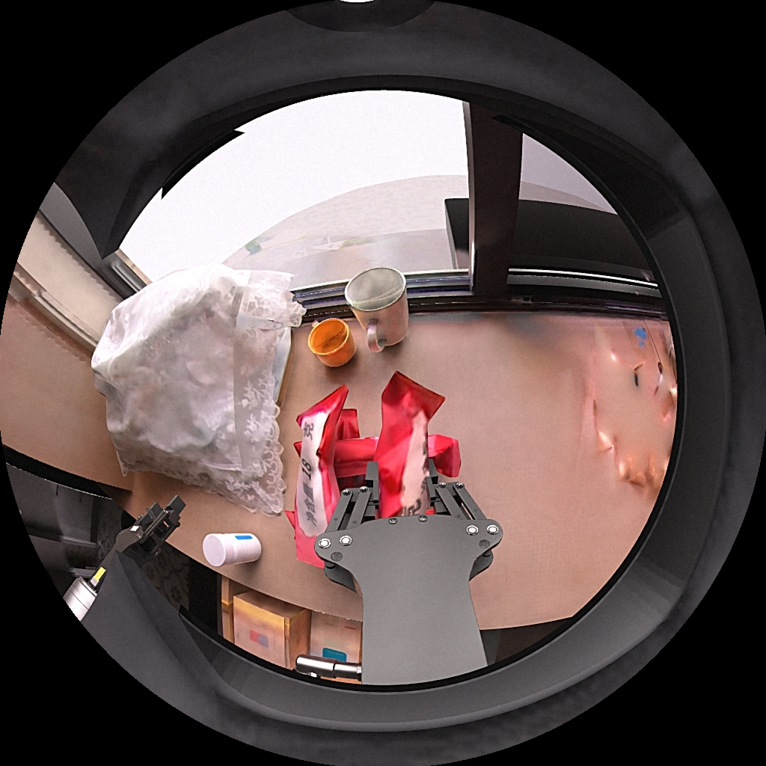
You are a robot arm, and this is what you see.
**Determine if the end effector, advanced 6.3 cm along its pointing direction, would still be short of the red snack packet at (321, 494).**
Nope.

**up or down, tool frame, gripper line to the white bottle at (244, 547), how far
Reply in plain English.**
Looks like 19.6 cm down.

**Is the orange cup at (331, 342) left or right of the gripper, and by how much? Reply in plain English.**
Best guess: 9.4 cm to the left.

